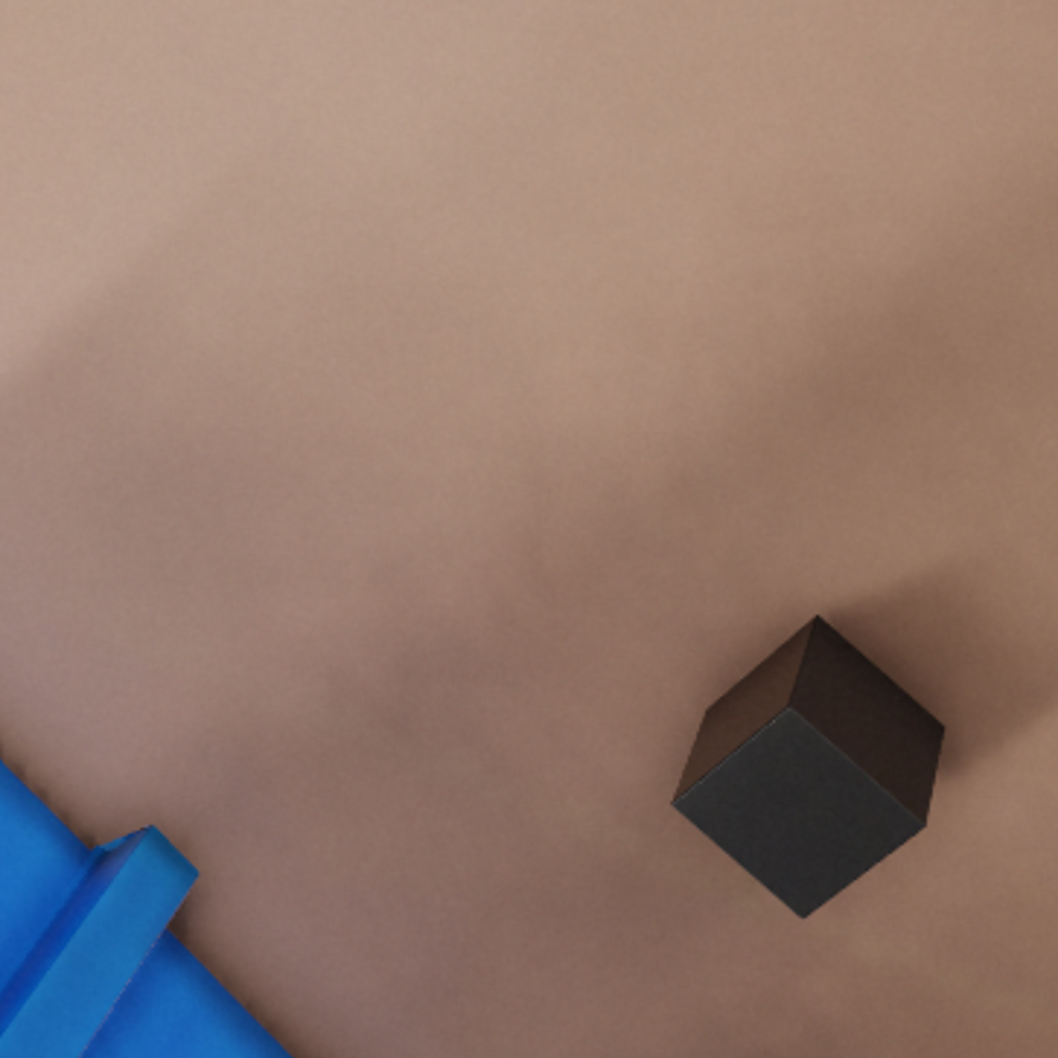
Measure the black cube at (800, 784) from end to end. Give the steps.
Physical span ≈ 4.8 cm
Endpoints: (734, 860), (891, 682)
Apparent span = √((891 − 734)² + (860 − 682)²) = 237 px
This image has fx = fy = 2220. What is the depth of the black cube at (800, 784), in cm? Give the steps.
Distance = focal length × physical span ÷ apparent span = 2220 × 4.8 ÷ 237 = 45.0 cm
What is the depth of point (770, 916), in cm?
48.4
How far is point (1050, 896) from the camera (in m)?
0.46
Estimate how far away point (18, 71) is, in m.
0.46
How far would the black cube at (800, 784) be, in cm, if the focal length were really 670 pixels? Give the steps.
Distance = focal length × physical span ÷ apparent span = 670 × 4.8 ÷ 237 = 13.6 cm
